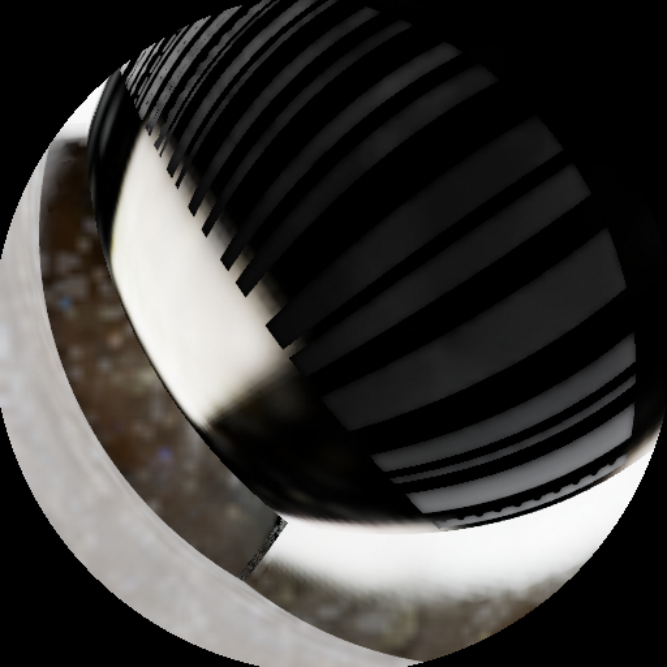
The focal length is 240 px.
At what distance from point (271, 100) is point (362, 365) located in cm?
48.8

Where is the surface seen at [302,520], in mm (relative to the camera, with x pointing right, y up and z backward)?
(-138, -843, -820)

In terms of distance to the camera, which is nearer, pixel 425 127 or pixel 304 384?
pixel 425 127

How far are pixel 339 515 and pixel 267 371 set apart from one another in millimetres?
595

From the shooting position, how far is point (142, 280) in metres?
0.629

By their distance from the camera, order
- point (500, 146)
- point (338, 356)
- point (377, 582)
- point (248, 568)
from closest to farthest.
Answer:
point (500, 146), point (338, 356), point (377, 582), point (248, 568)

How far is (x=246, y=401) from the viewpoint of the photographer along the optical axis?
566 mm

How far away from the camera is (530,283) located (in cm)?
22.0

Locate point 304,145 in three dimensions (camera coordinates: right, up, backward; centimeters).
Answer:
(-4.4, 28.1, -27.0)

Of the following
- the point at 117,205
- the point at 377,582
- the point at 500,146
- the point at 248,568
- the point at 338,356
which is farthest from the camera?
the point at 248,568

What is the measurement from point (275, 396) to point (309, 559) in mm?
781

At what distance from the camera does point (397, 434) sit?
398 mm

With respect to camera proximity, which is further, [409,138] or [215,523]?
[215,523]

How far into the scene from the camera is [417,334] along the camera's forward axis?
0.316m

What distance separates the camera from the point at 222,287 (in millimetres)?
447

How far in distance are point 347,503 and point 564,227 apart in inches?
31.89

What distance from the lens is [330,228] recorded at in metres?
0.310

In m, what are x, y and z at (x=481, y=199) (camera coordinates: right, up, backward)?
(0.179, 0.161, -0.213)

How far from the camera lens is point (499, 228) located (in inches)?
8.51

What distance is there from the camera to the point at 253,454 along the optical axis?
69.1cm

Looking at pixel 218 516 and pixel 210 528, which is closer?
pixel 210 528

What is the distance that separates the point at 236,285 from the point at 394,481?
0.547m

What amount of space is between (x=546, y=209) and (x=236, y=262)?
0.502 meters
